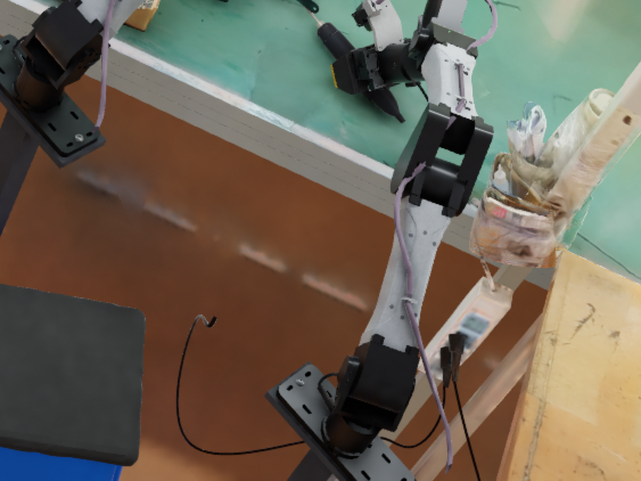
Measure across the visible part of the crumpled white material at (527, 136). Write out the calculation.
True span ≈ 8.3 cm
Opposite edges: (525, 103), (529, 162)
Apparent span = sqrt((529 - 525)^2 + (162 - 103)^2) = 59 px
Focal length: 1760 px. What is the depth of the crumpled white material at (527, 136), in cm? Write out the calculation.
Depth = focal length * true span / apparent span = 1760 * 8.3 / 59 = 247.6 cm
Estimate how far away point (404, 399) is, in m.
2.14
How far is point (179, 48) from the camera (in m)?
2.56
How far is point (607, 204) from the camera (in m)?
2.68
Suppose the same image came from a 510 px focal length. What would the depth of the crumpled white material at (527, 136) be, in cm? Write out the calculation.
Depth = focal length * true span / apparent span = 510 * 8.3 / 59 = 71.7 cm
